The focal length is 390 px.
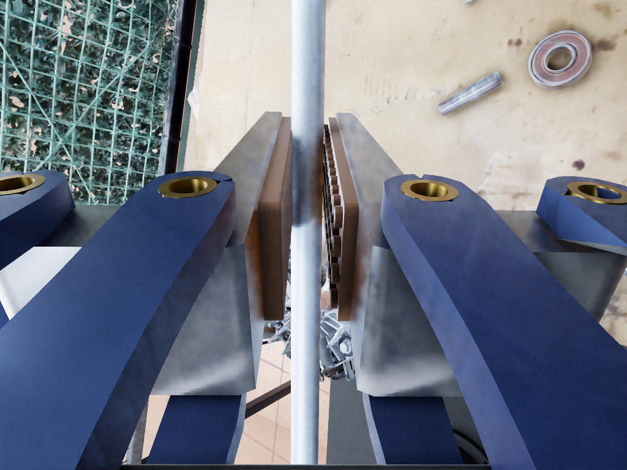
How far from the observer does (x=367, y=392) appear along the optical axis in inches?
1.98

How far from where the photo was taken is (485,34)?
1.075 ft

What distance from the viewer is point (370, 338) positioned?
46 millimetres

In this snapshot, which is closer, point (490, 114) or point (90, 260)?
point (90, 260)

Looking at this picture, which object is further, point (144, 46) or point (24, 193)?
point (144, 46)

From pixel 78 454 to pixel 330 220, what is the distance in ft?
0.162

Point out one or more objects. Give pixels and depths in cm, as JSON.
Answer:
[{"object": "bearing", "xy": [545, 47], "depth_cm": 29.5}, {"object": "small metal cylinder", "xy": [484, 88], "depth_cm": 31.9}]

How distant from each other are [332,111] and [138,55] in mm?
331

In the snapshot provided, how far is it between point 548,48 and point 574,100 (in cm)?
4.3

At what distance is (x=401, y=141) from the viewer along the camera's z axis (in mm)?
375

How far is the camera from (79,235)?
0.041m

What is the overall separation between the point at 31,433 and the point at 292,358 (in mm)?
81

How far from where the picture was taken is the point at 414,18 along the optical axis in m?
0.364

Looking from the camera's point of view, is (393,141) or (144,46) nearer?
(393,141)

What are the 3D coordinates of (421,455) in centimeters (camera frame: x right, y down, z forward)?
(1.2, 2.5, 4.4)

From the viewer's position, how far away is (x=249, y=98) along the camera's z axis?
0.493 m

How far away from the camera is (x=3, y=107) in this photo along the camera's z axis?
463mm

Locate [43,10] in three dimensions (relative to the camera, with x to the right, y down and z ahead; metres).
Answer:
(-0.332, -0.276, 0.478)
